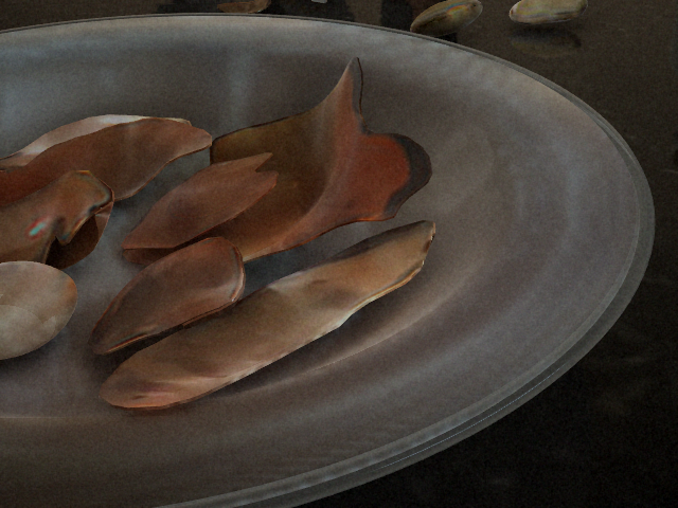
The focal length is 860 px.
Q: Does the onion skin at column 171, row 287 fall at a range of less than 7 cm from the camera? True or false?
A: False.
Q: What is the direct line distance between point column 255, row 427 and the onion skin at column 171, row 287?
A: Approx. 5.8 cm.
Q: Would you say point column 95, row 400 lies more than 30 cm from where the camera is? True or false?
A: False.
Q: Which sits in front relative to the camera, point column 228, row 0 or point column 614, row 267?
A: Point column 614, row 267.
Q: Find the depth of point column 9, row 121.
A: Approx. 25.0 cm.
Q: Distance between point column 95, row 400 and point column 614, row 267 please
A: Approx. 9.7 cm.
Q: Estimate the distance from the camera to point column 584, row 238.
A: Approx. 16.2 cm.
